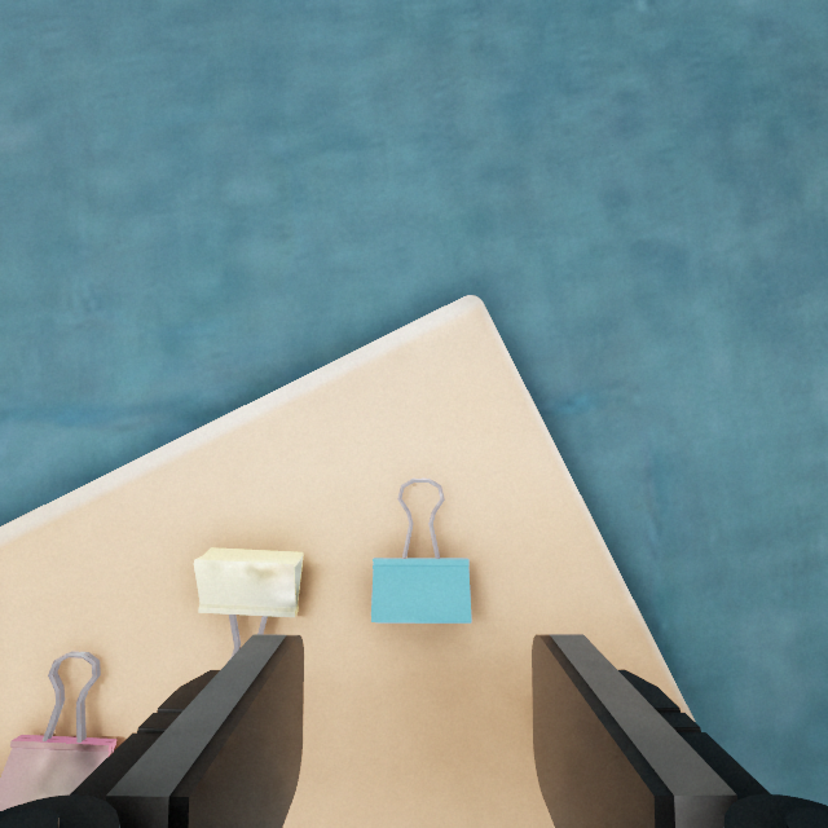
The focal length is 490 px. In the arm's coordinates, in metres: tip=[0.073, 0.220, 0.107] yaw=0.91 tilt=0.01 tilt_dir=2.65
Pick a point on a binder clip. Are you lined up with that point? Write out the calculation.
Binder clip: at (450, 603)
Going straight down, the gripper lands at: (416, 600)
Gap right in the image ≈ 0.009 m
Gap up in the image ≈ 0.000 m
Image right, in the arm's axes = (cos(yaw), sin(yaw)) = (cos(0.91), sin(0.91)) = (0.614, 0.790)
Image up, in the arm's axes = (-sin(yaw), cos(yaw)) = (-0.790, 0.614)
Move = gap right × image right + gap up × image up = 0.009 × (0.614, 0.790) + 0.000 × (-0.790, 0.614) = (0.006, 0.007) m
New position = tip + move = (0.073, 0.220) + (0.006, 0.007) = (0.079, 0.227) m
Length of the move = √(0.006² + 0.007²) = 0.009 m
Lined up (within 0.02 m)? 0.009 < 0.02, so yes
